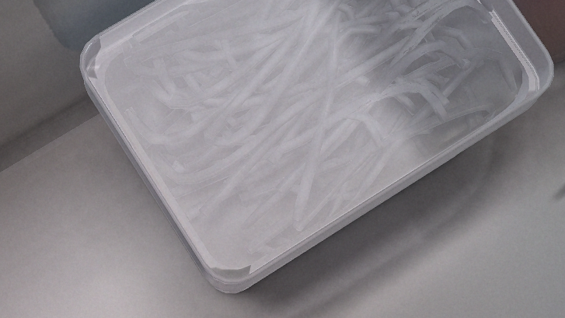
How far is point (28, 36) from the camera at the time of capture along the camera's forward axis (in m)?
0.33

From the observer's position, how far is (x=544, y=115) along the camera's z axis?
416 mm

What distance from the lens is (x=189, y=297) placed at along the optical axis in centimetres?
39.7

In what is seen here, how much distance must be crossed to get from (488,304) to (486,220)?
27mm

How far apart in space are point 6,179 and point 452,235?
5.55 inches

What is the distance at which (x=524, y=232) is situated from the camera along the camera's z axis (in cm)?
40.8

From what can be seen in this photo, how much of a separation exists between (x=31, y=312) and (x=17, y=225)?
0.03 m

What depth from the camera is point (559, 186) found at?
1.350 ft

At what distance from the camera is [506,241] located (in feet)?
1.33

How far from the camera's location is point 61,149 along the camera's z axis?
1.326 ft

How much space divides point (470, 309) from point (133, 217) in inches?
4.29

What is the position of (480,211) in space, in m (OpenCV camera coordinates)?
(0.063, 0.017, 0.408)

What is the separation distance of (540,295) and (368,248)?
56mm

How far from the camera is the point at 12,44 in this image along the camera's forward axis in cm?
33.2

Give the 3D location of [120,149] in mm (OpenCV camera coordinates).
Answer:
(-51, -3, 405)

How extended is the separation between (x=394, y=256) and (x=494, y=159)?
0.05 m

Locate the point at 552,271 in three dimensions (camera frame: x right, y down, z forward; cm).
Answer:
(8.5, 3.5, 40.5)

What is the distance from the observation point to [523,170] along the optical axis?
0.41 metres

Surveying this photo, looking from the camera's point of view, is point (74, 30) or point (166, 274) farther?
point (166, 274)

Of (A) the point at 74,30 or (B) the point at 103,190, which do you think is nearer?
(A) the point at 74,30
